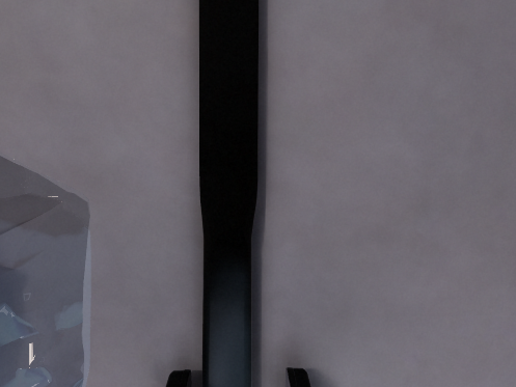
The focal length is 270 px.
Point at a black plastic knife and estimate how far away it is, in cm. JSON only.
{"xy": [222, 98], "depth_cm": 7.6}
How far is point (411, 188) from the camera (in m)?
0.082
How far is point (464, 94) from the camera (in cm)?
7.9
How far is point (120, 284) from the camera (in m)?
0.086
